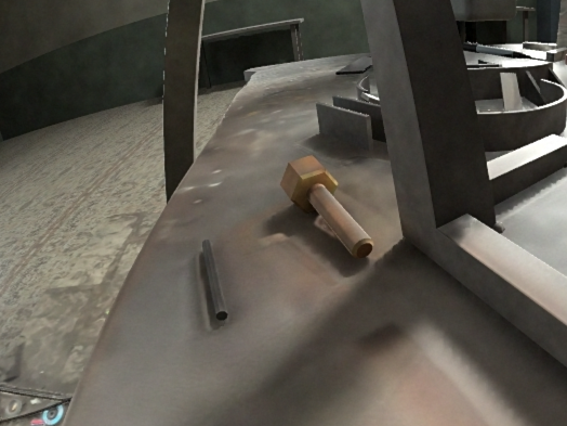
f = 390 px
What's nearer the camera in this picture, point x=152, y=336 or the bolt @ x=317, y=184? point x=152, y=336
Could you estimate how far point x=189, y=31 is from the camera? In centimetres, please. 27.2
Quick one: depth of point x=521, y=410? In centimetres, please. 8.6
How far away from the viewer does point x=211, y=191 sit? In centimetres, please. 26.2
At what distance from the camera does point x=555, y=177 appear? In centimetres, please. 16.5
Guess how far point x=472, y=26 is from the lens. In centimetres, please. 80.0
